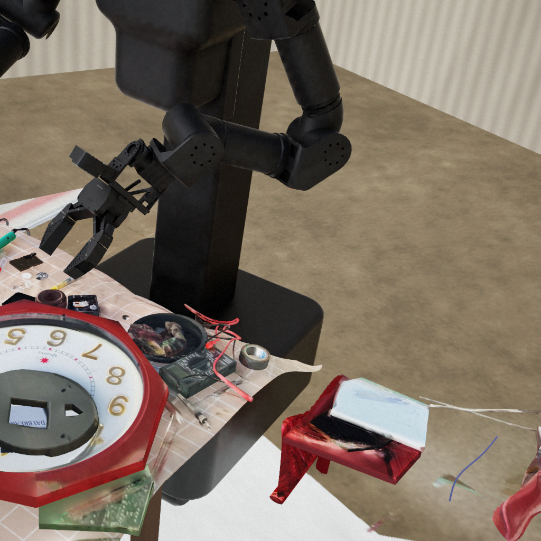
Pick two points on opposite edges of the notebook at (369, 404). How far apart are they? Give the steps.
Real size ≈ 20.7 cm
Edges: (338, 392), (426, 428)
Size in the image = sqrt((426 - 338)^2 + (428 - 392)^2) = 95 px
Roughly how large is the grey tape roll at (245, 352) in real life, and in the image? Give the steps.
Real size ≈ 5.7 cm
Edges: (239, 352), (268, 361)
Size in the image = sqrt((268 - 239)^2 + (361 - 352)^2) = 30 px
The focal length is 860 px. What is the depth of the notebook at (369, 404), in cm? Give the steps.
Depth = focal length * real size / size in the image = 860 * 20.7 / 95 = 187.4 cm
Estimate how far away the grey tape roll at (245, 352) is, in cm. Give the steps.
Depth = focal length * real size / size in the image = 860 * 5.7 / 30 = 163.4 cm
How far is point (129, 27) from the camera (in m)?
1.590
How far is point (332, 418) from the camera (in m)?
1.861
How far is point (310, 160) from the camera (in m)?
1.550
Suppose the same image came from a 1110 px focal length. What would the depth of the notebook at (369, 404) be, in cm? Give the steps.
Depth = focal length * real size / size in the image = 1110 * 20.7 / 95 = 241.9 cm
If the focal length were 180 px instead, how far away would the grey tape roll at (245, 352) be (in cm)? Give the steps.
Depth = focal length * real size / size in the image = 180 * 5.7 / 30 = 34.2 cm
